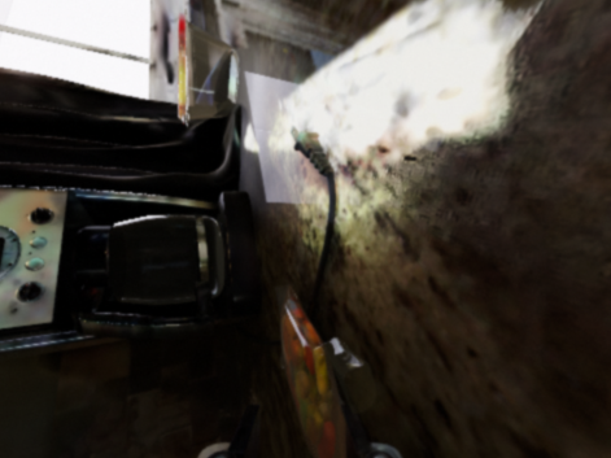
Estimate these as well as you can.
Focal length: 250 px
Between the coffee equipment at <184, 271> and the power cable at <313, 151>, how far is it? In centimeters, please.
24.9 cm
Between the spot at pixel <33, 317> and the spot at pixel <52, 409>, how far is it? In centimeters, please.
27.0 cm
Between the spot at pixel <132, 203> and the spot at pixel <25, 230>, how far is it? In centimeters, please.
11.5 cm
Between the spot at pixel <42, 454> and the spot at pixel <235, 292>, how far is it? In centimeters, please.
39.5 cm
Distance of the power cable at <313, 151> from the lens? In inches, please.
7.3 in
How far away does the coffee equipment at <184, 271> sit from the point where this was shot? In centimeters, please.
33.1 cm
